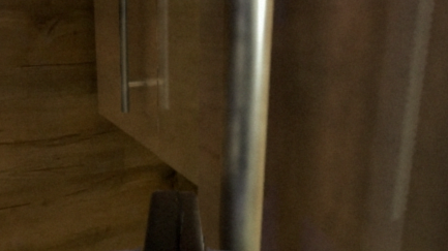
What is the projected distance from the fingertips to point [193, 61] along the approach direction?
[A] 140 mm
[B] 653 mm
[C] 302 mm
[C]
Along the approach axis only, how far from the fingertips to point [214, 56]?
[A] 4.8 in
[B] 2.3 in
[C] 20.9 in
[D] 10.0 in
[B]
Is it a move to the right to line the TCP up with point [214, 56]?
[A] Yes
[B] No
[A]
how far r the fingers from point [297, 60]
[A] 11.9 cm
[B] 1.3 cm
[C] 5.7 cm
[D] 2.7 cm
[C]
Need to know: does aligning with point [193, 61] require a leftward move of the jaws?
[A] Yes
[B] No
[B]
